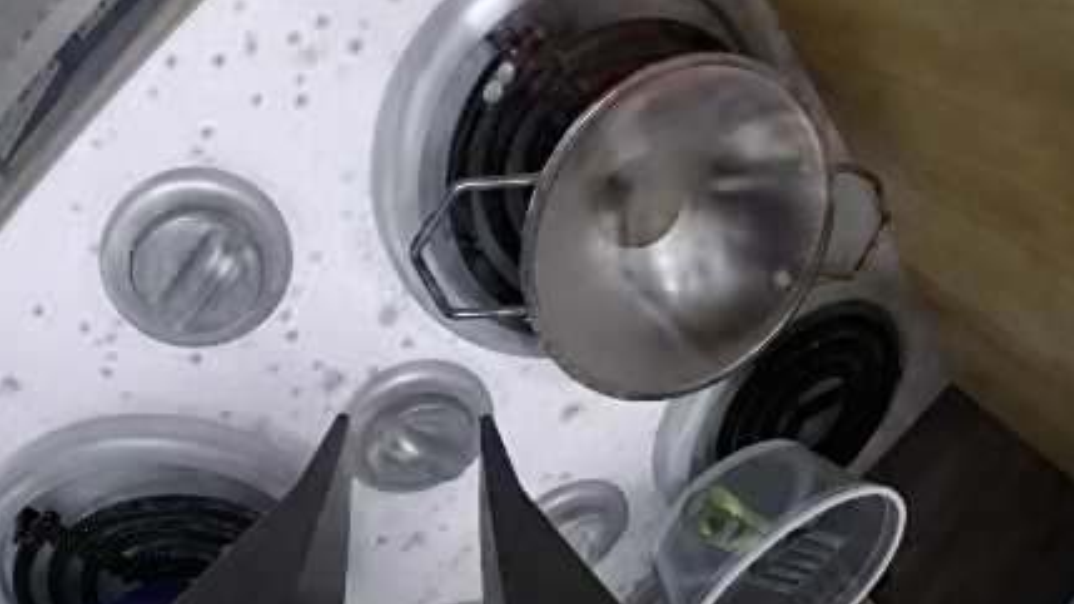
From the camera's point of view, is the clear plastic tub or the stove knob at 206,284 farther away? clear plastic tub
Does the stove knob at 206,284 measure less than 0.8 in from side to side? Answer yes or no. No.
Where along the depth axis is the silver metal pot, counting from the camera, in inches? 9.3
